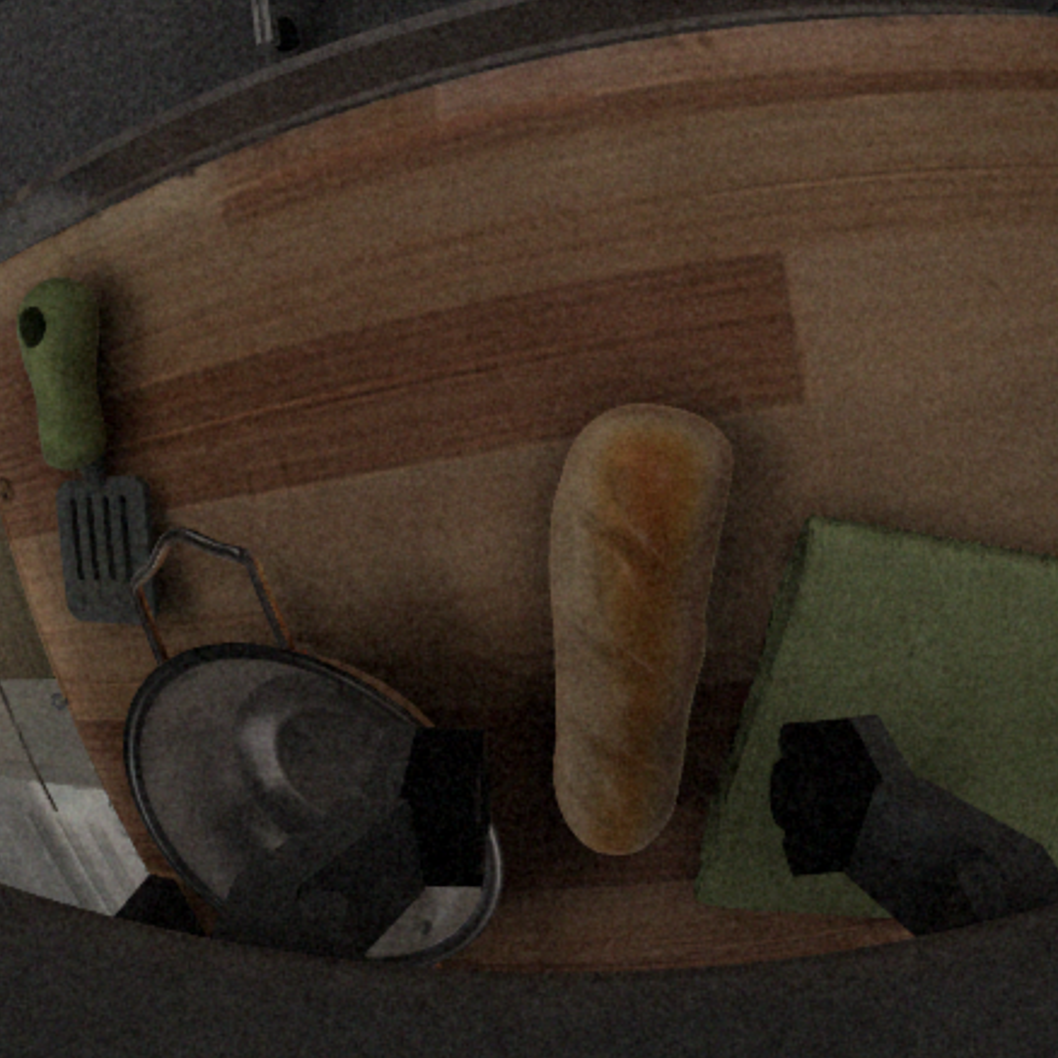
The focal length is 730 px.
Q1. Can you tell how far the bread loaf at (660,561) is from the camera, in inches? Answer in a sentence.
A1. The distance between the camera and the bread loaf at (660,561) comes out to 5.1 inches.

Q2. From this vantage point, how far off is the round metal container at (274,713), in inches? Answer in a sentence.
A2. Looking through the camera, the round metal container at (274,713) is about 6.9 inches away.

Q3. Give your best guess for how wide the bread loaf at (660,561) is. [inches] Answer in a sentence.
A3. Width-wise, the bread loaf at (660,561) comes in at 1.1 inches.

